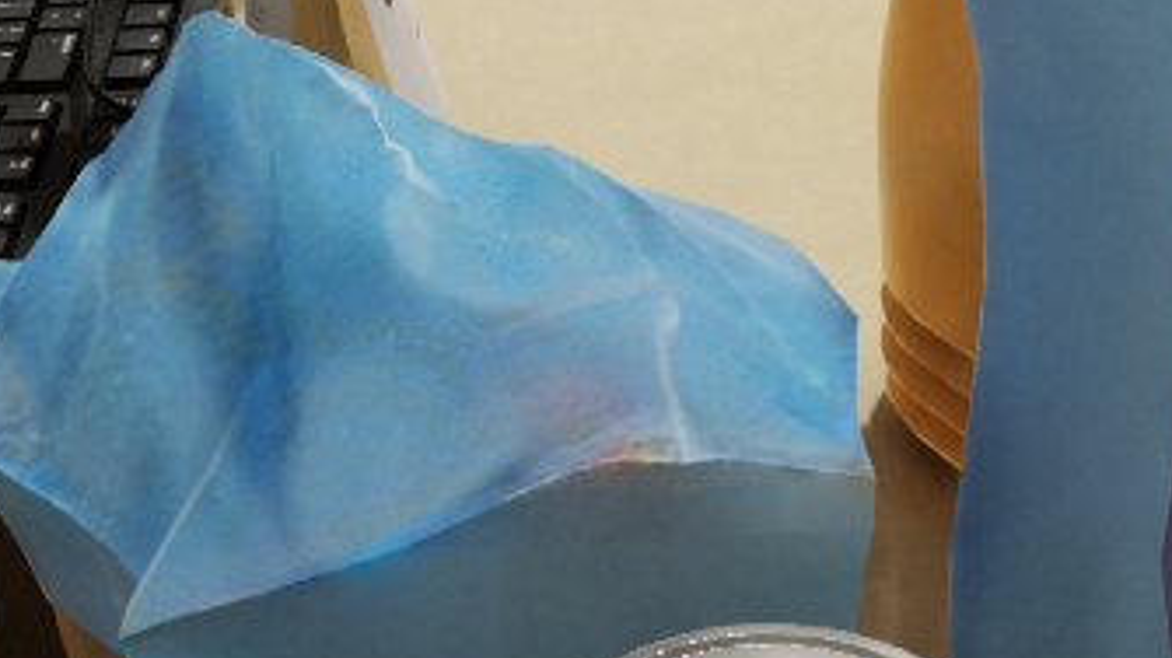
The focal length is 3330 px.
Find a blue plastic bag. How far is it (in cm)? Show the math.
Location: (229, 456)
Endpoints: (81, 626), (702, 203)
Size in pixels = sqrt((702 - 81)^2 + (626 - 203)^2) = 751 px
Real size: about 19.0 cm
Depth = focal length * real size / size in pixels = 3330 * 19.0 / 751 = 84.2 cm
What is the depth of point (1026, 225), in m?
0.73
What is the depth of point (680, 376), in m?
0.74
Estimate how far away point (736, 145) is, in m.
1.09
